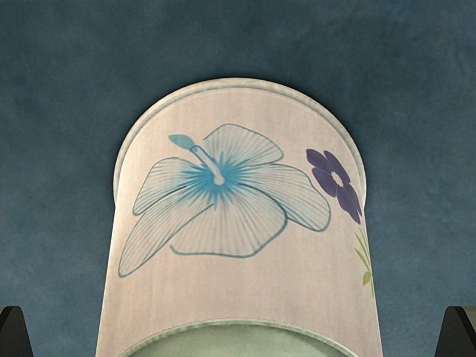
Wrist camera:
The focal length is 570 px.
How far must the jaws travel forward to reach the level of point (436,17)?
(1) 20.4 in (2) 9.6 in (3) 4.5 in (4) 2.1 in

4

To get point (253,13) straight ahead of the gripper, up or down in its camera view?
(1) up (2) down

1

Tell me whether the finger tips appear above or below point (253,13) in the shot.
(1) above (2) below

2

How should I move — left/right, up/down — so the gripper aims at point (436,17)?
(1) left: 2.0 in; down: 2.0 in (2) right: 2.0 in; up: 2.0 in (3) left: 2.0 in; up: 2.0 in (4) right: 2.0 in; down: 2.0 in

2

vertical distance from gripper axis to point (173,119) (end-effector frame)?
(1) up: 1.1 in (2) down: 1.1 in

1

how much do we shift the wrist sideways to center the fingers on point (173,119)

left: 0.6 in

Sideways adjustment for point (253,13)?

right: 0.2 in

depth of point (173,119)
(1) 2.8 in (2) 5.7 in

2

